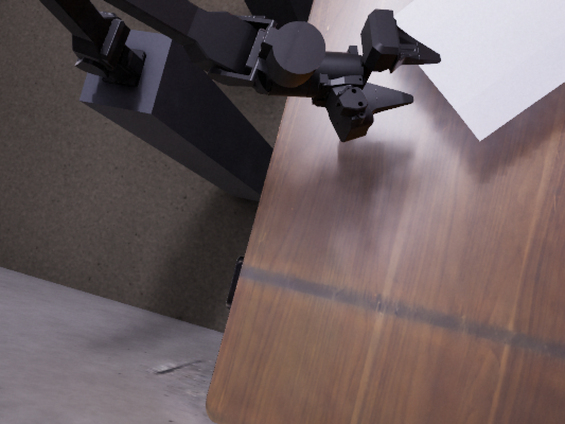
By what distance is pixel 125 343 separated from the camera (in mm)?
1242

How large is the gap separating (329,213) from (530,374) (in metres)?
0.350

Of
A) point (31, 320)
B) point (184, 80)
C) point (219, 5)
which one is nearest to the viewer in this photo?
point (184, 80)

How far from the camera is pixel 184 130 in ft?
3.593

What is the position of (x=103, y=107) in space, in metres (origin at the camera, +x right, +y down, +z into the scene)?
(-0.311, -0.182, 1.004)

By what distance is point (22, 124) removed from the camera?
2048 mm

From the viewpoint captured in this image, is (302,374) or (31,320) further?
(31,320)

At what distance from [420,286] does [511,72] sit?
31.3cm

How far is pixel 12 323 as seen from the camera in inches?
45.60

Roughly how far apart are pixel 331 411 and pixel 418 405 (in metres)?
0.121

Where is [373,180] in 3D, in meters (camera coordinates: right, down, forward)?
(0.135, -0.046, 0.858)

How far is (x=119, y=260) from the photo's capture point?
6.166 ft

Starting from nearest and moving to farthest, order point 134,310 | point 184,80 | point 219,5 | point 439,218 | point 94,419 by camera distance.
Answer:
point 94,419
point 439,218
point 184,80
point 134,310
point 219,5

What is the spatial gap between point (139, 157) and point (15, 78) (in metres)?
0.596

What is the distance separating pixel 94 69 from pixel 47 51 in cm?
136.9

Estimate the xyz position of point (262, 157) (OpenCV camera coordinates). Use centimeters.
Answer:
(-5.5, -15.0, 158.4)

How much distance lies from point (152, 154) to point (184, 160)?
1.952 ft

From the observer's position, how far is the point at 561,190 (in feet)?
2.617

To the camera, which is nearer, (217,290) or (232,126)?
(232,126)

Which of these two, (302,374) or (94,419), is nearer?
(94,419)

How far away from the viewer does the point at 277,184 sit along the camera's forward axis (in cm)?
89.0

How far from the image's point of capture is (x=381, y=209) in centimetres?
84.9

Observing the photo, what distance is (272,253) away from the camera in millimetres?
874
